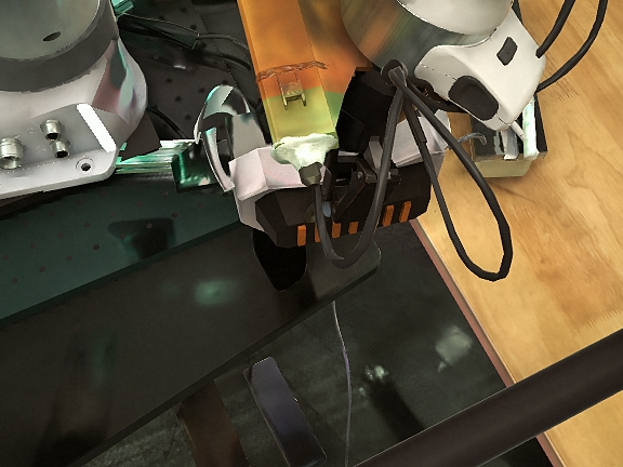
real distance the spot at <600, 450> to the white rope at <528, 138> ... 0.28 m
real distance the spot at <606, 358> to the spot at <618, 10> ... 0.64 m
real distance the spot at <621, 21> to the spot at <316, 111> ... 0.59 m
